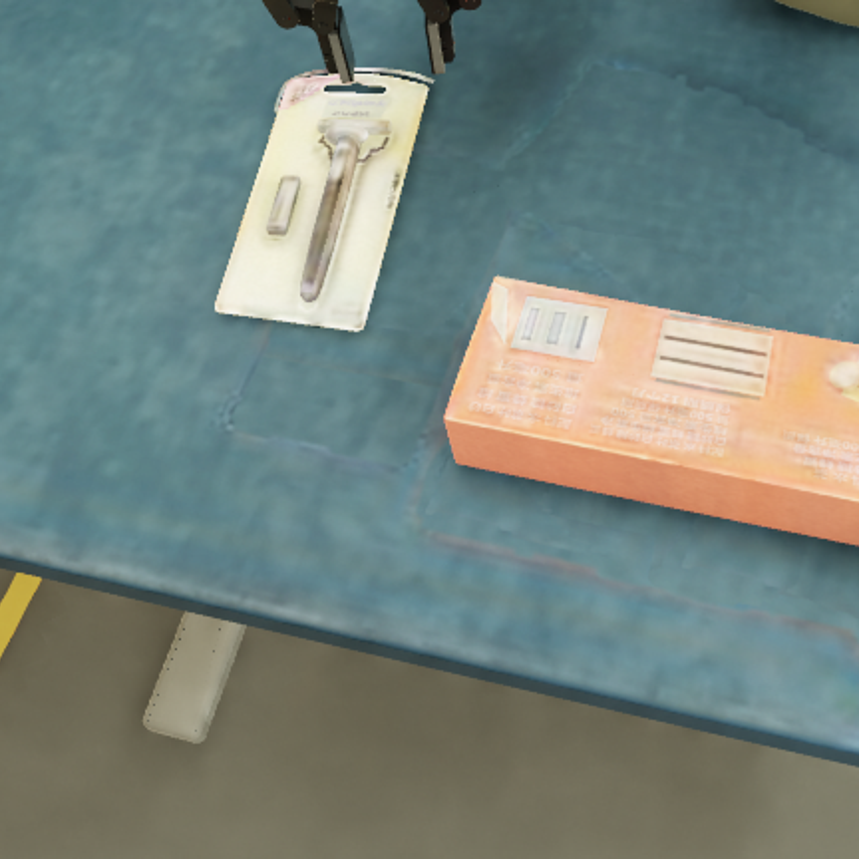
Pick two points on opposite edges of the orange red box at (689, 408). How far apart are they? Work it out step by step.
Actual span: about 9.7 cm
Endpoints: (671, 506), (706, 318)
Span in the image = sqrt((706 - 671)^2 + (506 - 318)^2) = 191 px
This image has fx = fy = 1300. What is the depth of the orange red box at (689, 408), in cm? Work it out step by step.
Depth = focal length * actual span / span in the image = 1300 * 9.7 / 191 = 66.0 cm
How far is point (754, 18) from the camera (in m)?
0.82
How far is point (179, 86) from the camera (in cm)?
85.8
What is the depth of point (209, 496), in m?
0.71
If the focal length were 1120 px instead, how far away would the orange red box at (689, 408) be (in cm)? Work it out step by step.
Depth = focal length * actual span / span in the image = 1120 * 9.7 / 191 = 56.9 cm
